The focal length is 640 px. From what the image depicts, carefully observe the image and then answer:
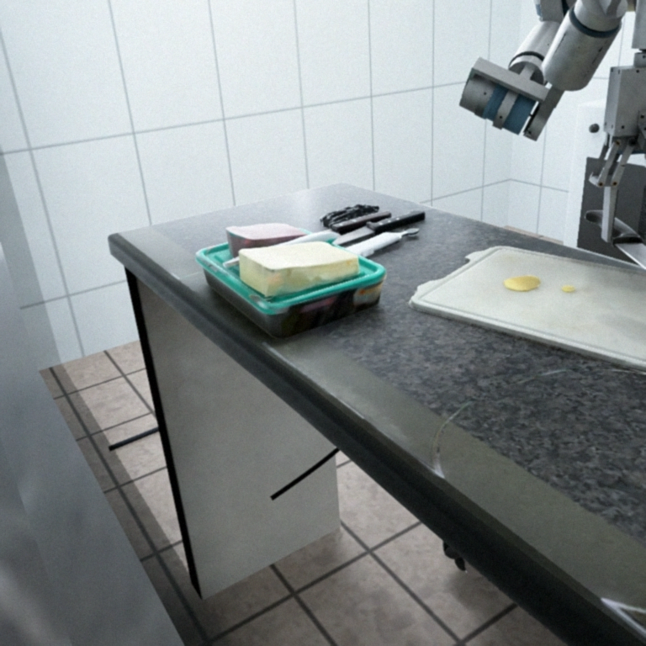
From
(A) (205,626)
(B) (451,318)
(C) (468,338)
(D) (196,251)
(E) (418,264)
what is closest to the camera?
(C) (468,338)

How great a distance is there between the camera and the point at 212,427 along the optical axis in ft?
4.69

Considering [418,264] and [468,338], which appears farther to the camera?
[418,264]

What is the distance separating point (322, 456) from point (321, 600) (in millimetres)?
343

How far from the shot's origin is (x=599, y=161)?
875mm

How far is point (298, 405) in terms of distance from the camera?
28.57 inches

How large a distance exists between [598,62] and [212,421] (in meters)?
1.00

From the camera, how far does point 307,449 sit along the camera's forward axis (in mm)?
1612

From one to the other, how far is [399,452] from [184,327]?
799 millimetres

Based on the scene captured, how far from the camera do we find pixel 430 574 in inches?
63.82

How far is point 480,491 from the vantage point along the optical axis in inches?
21.33

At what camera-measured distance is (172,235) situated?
1.24 metres

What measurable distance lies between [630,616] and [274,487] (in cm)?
123.1

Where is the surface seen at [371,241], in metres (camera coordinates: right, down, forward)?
(0.081, -0.137, 1.084)

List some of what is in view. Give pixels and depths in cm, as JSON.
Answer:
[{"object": "white cutting board", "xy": [589, 309], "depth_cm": 81.8}, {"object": "knife", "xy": [409, 220], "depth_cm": 119.4}, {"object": "yellow potato slice", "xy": [530, 284], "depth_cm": 89.3}, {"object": "plastic box", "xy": [328, 311], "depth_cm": 83.4}, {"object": "flat white peeler", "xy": [372, 249], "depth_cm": 106.2}, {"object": "pale yellow cheese block", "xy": [254, 266], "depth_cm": 82.7}]

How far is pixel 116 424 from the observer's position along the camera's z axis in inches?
91.19

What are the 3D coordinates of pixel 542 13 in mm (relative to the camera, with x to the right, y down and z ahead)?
(399, -561, 1170)

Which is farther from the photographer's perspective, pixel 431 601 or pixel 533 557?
pixel 431 601
